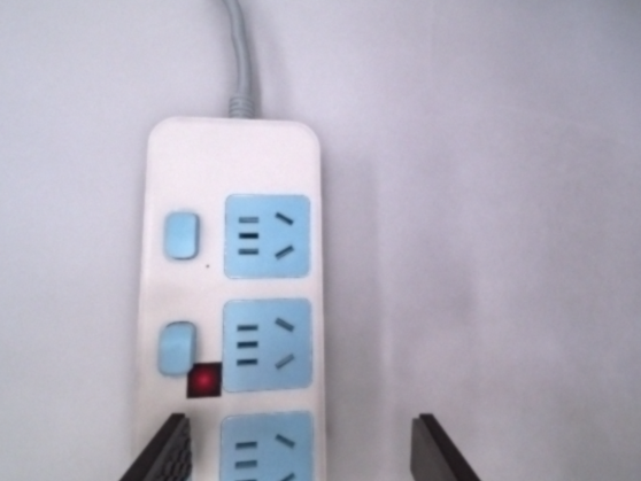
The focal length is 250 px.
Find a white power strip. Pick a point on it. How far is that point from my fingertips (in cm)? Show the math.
Where the fingertips would meet: pixel (302, 411), depth ≈ 9.9 cm
White power strip: pixel (248, 227), depth ≈ 9.8 cm
Ahead = object depth − fingertip depth = 9.8 − 9.9 = -0.1 cm
Right of the fingertips ≈ -2.1 cm
Down from the fingertips ≈ -7.4 cm
Total distance = √(ahead² + right² + down²) = √((-0.1)² + (-2.1)² + (-7.4)²) = 7.7 cm
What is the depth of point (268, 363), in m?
0.093
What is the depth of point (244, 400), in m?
0.092
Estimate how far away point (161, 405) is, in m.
0.089
